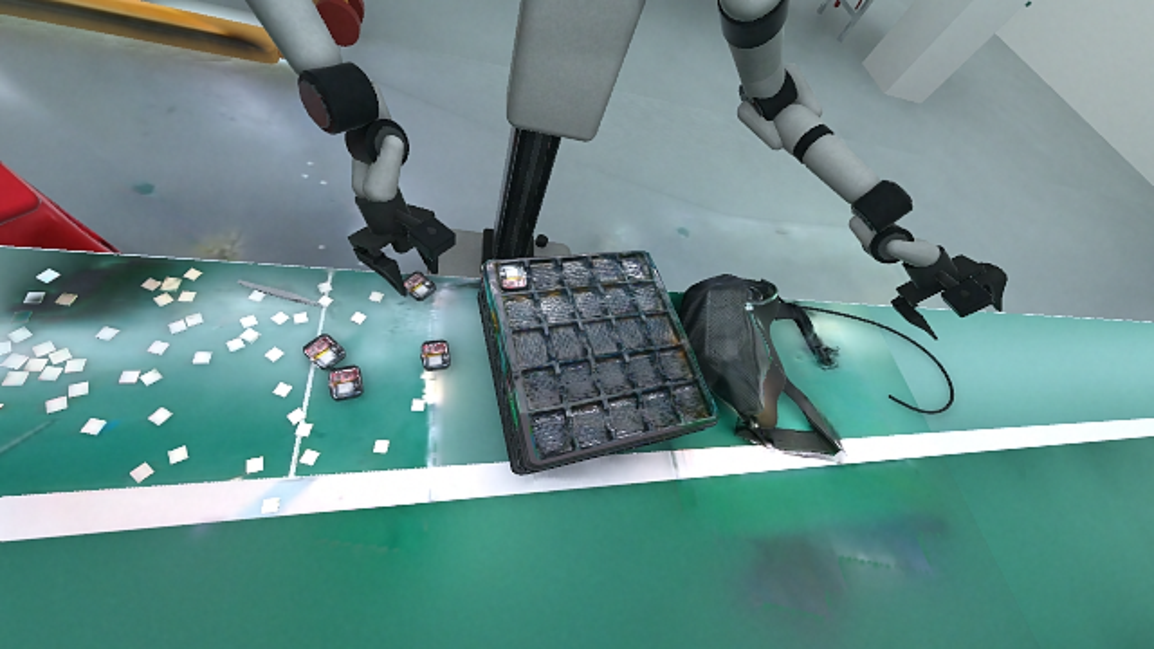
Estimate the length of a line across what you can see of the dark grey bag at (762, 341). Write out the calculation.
Real size: about 32.5 cm
Opposite edges: (734, 275), (809, 452)
Apparent size = sqrt((809 - 734)^2 + (452 - 275)^2) = 192 px
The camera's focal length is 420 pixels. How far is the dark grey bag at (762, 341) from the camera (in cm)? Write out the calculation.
Distance = focal length * real size / apparent size = 420 * 32.5 / 192 = 71.1 cm
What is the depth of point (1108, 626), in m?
0.717
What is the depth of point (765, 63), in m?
0.644
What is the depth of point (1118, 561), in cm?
79.5
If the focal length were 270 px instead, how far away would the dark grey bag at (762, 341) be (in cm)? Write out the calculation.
Distance = focal length * real size / apparent size = 270 * 32.5 / 192 = 45.7 cm
